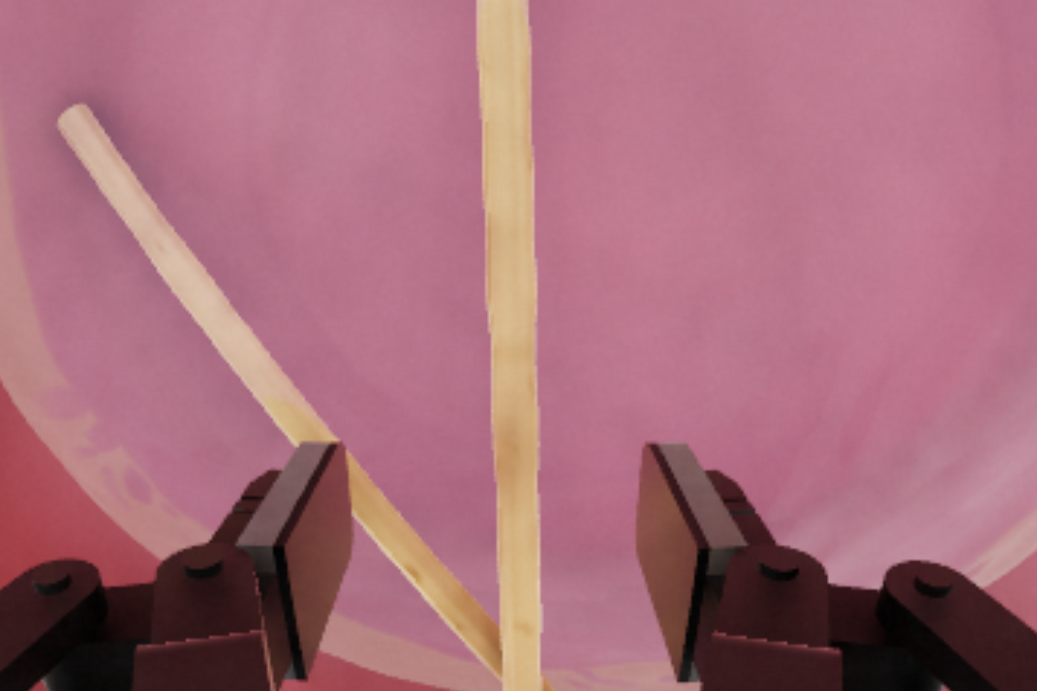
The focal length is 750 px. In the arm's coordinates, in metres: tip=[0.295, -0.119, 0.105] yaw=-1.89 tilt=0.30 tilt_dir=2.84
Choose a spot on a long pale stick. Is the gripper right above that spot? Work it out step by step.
Long pale stick: pixel (428, 582)
Spot straight below the gripper: (494, 359)
Gap right in the picture ≈ -0.019 m
Gap up in the picture ≈ -0.072 m
Picture right, in the arm's axes = (cos(yaw), sin(yaw)) = (cos(-1.89), sin(-1.89)) = (-0.314, -0.949)
Picture up, in the arm's axes = (-sin(yaw), cos(yaw)) = (0.949, -0.314)
Move = gap right · picture right + gap up · picture up = -0.019 · (-0.314, -0.949) + (-0.072) · (0.949, -0.314) = (-0.062, 0.041) m
New position = tip + move = (0.295, -0.119) + (-0.062, 0.041) = (0.233, -0.078) m
Distance to move = √((-0.062)² + 0.041²) = 0.074 m
Lined up (within 0.02 m)? 0.074 ≥ 0.02, so no
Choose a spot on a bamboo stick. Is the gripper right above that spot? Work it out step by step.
Bamboo stick: pixel (509, 245)
Spot straight below the gripper: (494, 359)
Gap right in the picture ≈ 0.003 m
Gap up in the picture ≈ 0.024 m
Picture right, in the arm's axes = (cos(yaw), sin(yaw)) = (cos(-1.89), sin(-1.89)) = (-0.314, -0.949)
Picture up, in the arm's axes = (-sin(yaw), cos(yaw)) = (0.949, -0.314)
Move = gap right · picture right + gap up · picture up = 0.003 · (-0.314, -0.949) + 0.024 · (0.949, -0.314) = (0.022, -0.010) m
New position = tip + move = (0.295, -0.119) + (0.022, -0.010) = (0.317, -0.129) m
Distance to move = √(0.022² + (-0.010)²) = 0.024 m
Lined up (within 0.02 m)? 0.024 ≥ 0.02, so no
